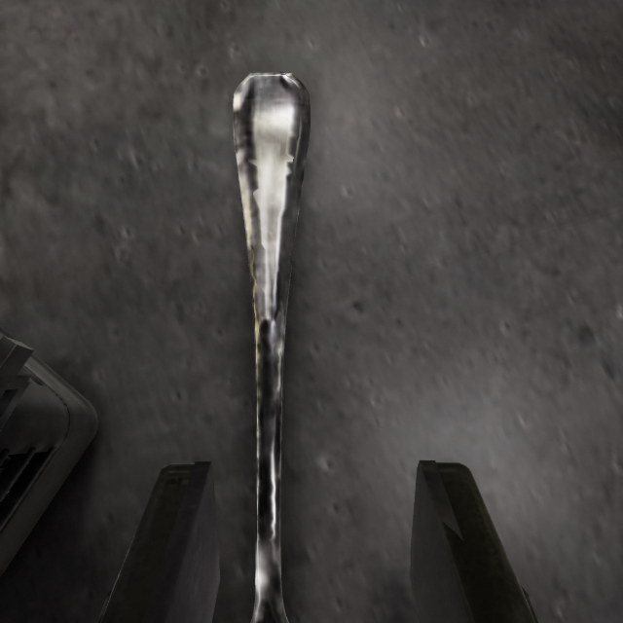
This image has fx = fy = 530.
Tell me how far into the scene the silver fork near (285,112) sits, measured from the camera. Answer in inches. 5.4 in.
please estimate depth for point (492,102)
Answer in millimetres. 142 mm.
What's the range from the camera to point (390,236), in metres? 0.135 m.
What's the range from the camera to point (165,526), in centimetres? 6.5 cm.
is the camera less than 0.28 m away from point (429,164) Yes.
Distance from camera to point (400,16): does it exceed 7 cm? Yes.
